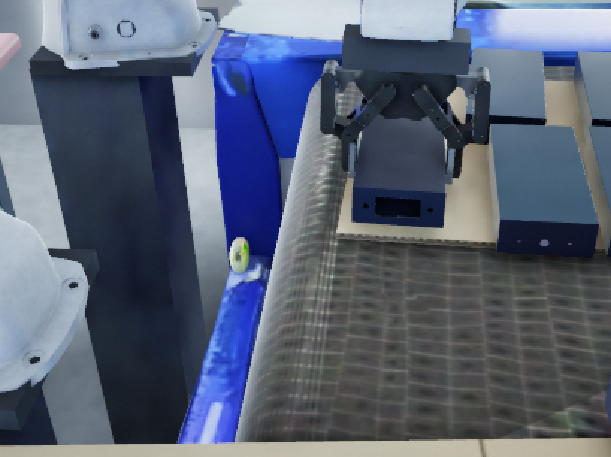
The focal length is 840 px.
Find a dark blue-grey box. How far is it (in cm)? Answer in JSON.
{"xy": [541, 185], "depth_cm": 71.2}
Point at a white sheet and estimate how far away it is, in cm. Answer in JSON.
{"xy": [286, 6], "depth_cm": 113.9}
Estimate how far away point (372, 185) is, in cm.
69.3
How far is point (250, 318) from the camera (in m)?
1.063
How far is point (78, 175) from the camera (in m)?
1.133
